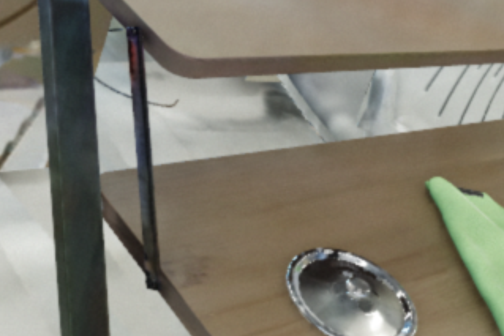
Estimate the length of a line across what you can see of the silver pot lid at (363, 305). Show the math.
True span ≈ 9.7 cm
Edges: (288, 268), (415, 331)
Apparent span = √((415 − 288)² + (331 − 268)²) = 142 px
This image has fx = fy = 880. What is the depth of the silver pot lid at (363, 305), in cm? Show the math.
Distance from the camera = focal length × true span / apparent span = 880 × 9.7 / 142 = 60.1 cm
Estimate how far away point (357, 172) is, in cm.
75.6
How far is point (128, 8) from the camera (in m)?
0.556
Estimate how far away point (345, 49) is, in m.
0.629
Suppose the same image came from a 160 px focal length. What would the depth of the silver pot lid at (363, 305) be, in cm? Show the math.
Distance from the camera = focal length × true span / apparent span = 160 × 9.7 / 142 = 10.9 cm
